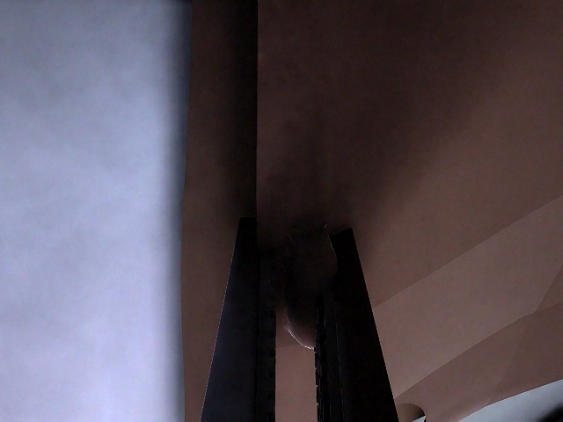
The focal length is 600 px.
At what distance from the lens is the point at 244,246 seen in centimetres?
12.5

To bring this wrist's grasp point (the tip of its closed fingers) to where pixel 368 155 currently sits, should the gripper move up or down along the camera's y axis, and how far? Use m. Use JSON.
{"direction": "up", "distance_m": 0.023}

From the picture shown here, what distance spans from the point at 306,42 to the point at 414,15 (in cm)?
2.1

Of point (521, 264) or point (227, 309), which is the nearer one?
point (227, 309)

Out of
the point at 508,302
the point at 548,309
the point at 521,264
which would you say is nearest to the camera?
the point at 521,264

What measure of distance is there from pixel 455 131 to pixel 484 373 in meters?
0.197

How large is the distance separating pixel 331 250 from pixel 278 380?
5.8 cm

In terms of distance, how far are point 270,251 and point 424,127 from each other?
0.040 metres

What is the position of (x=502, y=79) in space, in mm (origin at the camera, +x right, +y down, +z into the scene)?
(47, -28, 128)

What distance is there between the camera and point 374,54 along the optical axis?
101 mm

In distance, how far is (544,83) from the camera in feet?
0.458

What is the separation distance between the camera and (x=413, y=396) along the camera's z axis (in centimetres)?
25.5

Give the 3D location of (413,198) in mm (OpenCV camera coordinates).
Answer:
(30, -3, 136)

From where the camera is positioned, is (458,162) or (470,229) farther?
(470,229)

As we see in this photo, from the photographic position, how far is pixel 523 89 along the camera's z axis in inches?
5.33

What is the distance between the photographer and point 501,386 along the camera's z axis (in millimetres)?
319

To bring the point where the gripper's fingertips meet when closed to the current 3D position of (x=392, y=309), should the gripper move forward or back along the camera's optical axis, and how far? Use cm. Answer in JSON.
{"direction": "forward", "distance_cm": 3.2}

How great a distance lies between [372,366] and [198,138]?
0.059 meters

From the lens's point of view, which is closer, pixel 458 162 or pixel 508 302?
pixel 458 162

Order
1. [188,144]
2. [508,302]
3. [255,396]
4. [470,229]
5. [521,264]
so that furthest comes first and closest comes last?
[508,302] > [521,264] > [470,229] > [188,144] > [255,396]

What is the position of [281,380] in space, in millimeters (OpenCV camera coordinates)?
(0, 46, 163)

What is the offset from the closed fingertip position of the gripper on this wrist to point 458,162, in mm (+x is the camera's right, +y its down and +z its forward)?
(38, -23, 1)

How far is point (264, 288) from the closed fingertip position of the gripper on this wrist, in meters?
0.020

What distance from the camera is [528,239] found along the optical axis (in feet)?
0.658

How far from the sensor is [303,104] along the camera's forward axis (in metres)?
0.100

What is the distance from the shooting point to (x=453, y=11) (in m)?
0.105

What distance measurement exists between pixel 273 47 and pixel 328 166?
28 mm
